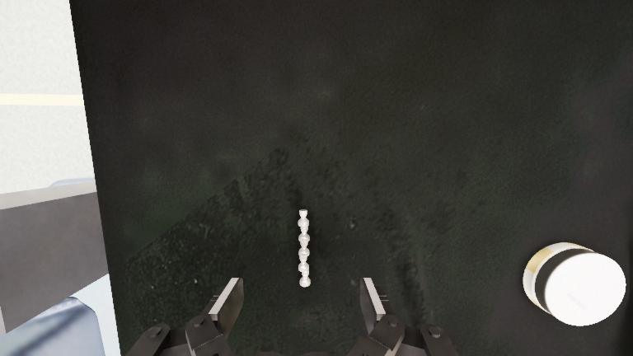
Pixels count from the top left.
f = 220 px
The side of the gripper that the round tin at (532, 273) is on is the right.
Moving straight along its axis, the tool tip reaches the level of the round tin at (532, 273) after five centimetres.
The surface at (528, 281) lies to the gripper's right.
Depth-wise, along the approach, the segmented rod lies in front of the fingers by five centimetres.
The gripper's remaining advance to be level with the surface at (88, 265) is sixteen centimetres.
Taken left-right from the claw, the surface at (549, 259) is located twenty-four centimetres to the right.
